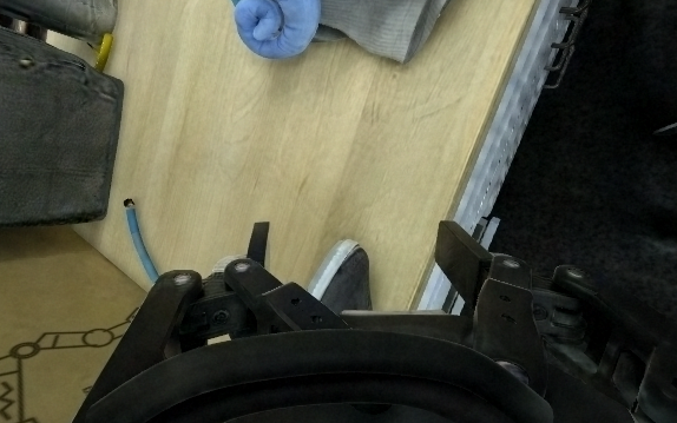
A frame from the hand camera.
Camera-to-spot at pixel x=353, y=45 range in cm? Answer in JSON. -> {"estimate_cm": 33.7}
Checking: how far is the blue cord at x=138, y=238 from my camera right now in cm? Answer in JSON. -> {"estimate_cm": 49.3}
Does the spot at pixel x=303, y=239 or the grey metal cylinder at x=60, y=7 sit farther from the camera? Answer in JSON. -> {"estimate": "grey metal cylinder at x=60, y=7"}
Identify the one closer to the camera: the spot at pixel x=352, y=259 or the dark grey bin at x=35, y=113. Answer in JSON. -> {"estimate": "spot at pixel x=352, y=259"}
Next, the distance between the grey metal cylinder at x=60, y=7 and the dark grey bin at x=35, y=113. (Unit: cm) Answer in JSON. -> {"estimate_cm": 16.8}
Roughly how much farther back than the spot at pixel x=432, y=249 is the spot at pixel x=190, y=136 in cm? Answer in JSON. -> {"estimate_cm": 12.5}
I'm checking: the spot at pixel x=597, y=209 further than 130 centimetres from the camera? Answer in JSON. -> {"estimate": false}
